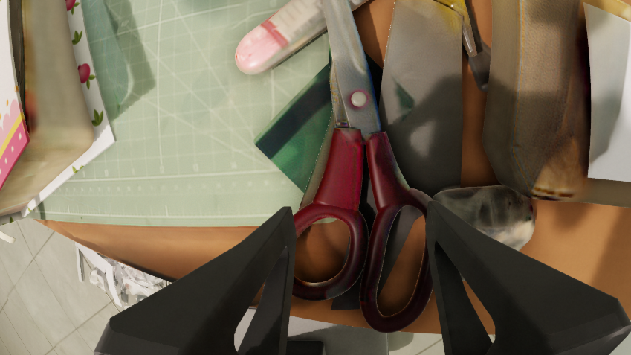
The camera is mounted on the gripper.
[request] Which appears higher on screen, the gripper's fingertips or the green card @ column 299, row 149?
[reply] The green card @ column 299, row 149.
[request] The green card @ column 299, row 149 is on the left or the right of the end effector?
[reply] Left.
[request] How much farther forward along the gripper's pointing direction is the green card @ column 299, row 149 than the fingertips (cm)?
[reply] Roughly 6.6 cm.
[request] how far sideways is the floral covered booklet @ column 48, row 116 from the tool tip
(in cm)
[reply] 18.7 cm to the left.
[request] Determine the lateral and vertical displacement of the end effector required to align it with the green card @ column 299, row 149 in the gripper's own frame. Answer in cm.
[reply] 3.1 cm to the left / 1.0 cm down.
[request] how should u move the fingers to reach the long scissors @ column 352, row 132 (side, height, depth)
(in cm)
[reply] 0.2 cm to the left / 0.2 cm up / 6.4 cm forward.
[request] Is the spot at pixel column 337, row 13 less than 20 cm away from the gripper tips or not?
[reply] Yes.
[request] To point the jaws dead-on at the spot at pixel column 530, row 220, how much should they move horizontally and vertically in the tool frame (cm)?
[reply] 10.3 cm to the right / 4.2 cm down.
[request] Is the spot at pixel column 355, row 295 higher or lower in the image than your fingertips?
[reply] Lower.
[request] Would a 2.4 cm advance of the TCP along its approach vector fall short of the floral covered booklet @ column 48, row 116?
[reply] Yes.
